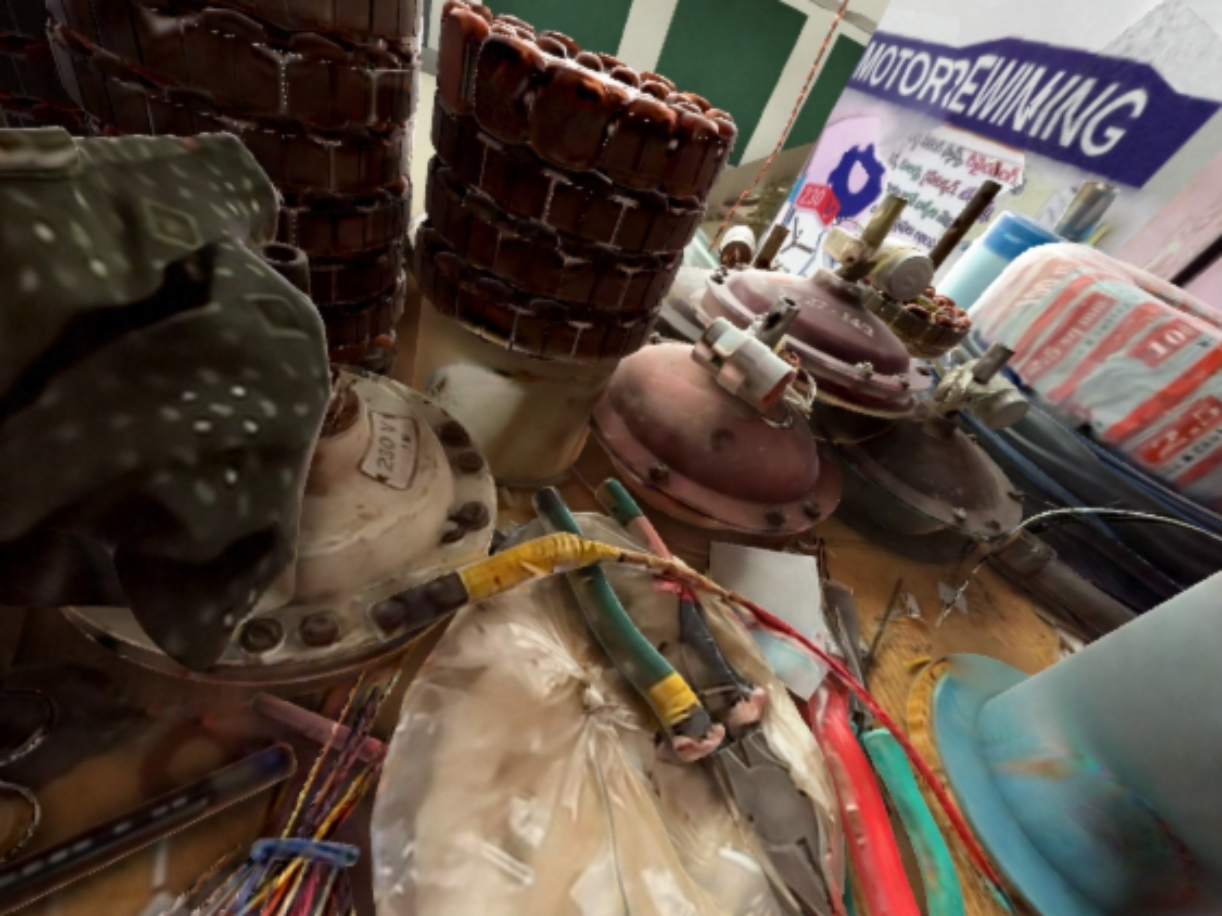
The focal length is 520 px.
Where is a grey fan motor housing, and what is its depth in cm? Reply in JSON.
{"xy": [938, 491], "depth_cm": 35.0}
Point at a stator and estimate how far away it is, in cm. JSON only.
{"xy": [647, 146], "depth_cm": 17.6}
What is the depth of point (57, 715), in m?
0.16
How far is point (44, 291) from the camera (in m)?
0.10
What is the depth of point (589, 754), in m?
0.17
